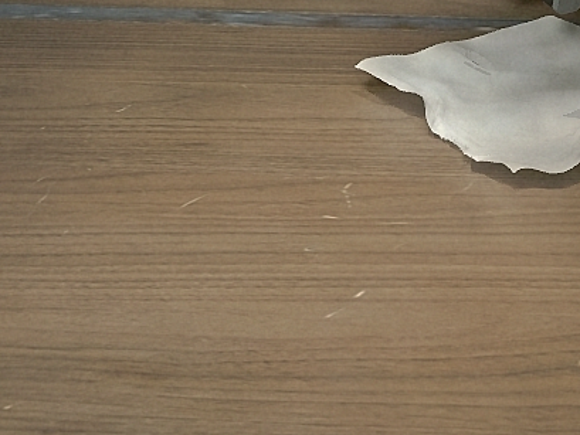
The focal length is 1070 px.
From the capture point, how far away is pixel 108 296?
0.45 metres

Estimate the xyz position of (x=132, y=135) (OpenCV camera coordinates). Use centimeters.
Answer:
(-7.9, -4.1, 54.0)

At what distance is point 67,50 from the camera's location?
606 millimetres

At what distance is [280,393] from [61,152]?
0.624 feet

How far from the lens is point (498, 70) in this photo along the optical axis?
1.957 ft

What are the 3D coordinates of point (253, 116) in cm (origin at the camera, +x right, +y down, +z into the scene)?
(-1.9, -5.2, 55.6)

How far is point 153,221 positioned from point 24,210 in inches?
2.34

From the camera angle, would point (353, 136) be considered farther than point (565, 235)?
Yes

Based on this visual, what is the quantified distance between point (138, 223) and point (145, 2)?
8.55 inches

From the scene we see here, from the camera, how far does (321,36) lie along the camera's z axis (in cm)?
62.6

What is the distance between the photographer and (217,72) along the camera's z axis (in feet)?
1.94

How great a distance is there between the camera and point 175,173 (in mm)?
515

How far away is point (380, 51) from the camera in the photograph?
0.61m

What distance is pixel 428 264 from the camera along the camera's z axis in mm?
466

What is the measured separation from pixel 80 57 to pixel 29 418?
26.4cm

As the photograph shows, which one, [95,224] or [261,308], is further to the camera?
[95,224]

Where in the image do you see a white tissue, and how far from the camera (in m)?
[552,92], 0.578 m

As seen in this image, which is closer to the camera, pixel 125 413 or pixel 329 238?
pixel 125 413
